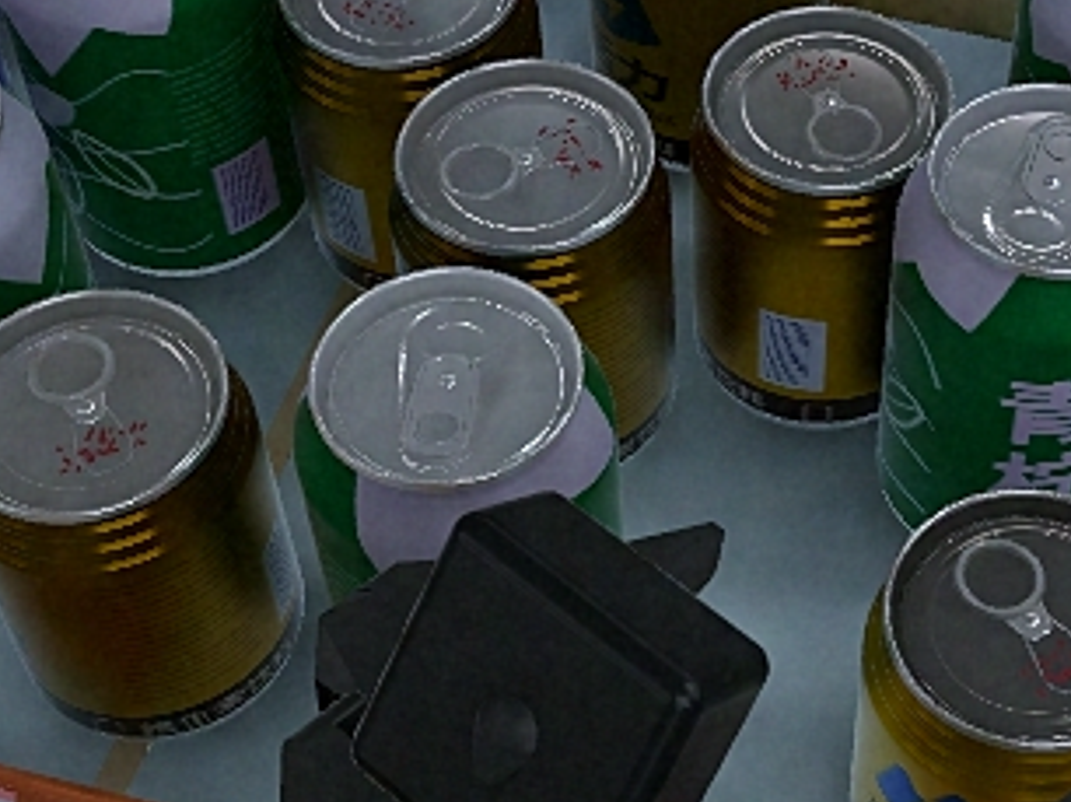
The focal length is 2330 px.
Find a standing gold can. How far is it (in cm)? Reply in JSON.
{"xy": [61, 513], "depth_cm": 46.4}
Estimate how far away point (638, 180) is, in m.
0.532
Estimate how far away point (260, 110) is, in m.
0.584
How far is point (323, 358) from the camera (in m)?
0.463
